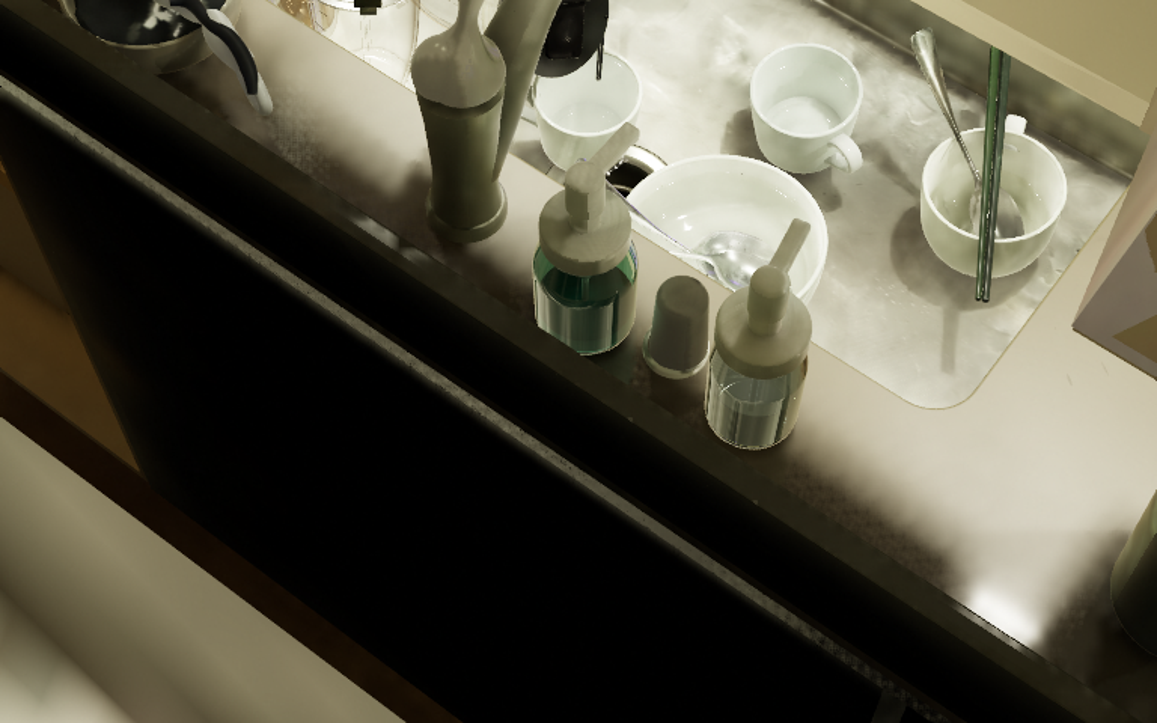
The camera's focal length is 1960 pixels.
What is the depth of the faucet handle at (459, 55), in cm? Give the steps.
Real size ≈ 5.8 cm
Opposite edges: (410, 71), (495, 44)
Size in the image = sqrt((495 - 410)^2 + (71 - 44)^2) = 89 px
Depth = focal length * real size / size in the image = 1960 * 5.8 / 89 = 127.7 cm
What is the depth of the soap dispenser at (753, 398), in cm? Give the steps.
Real size ≈ 6.1 cm
Opposite edges: (705, 391), (799, 406)
Size in the image = sqrt((799 - 705)^2 + (406 - 391)^2) = 95 px
Depth = focal length * real size / size in the image = 1960 * 6.1 / 95 = 125.9 cm
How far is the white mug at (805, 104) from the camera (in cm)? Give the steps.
Real size ≈ 10.6 cm
Opposite edges: (805, 42), (805, 173)
Size in the image = 173 - 42 = 131 px
Depth = focal length * real size / size in the image = 1960 * 10.6 / 131 = 158.6 cm
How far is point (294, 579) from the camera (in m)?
2.040
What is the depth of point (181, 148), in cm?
131.3
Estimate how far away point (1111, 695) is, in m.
1.190
